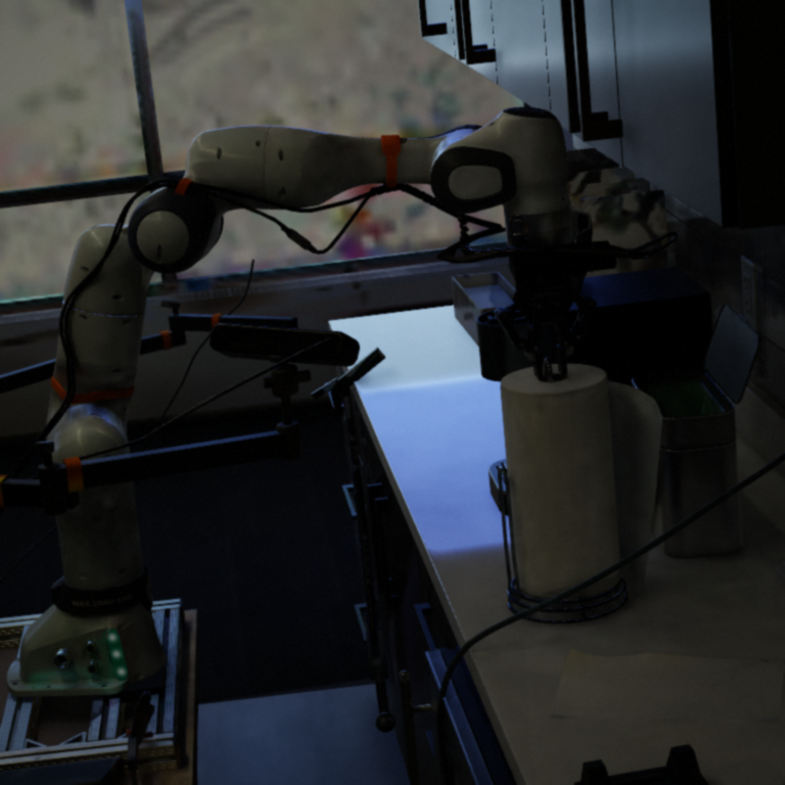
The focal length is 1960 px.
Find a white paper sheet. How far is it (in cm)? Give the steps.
Pixel: (762, 690)
Opposite edges: (560, 682), (781, 691)
Size in pixels = √((781 − 560)² + (691 − 682)²) = 221 px
True size ≈ 27.5 cm
Depth = focal length × true size ÷ size in pixels = 1960 × 27.5 ÷ 221 = 243.9 cm
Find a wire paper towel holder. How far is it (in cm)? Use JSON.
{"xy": [513, 583], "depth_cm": 272.3}
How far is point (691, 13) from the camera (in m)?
2.098
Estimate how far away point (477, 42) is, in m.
3.578
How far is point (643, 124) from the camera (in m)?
2.386
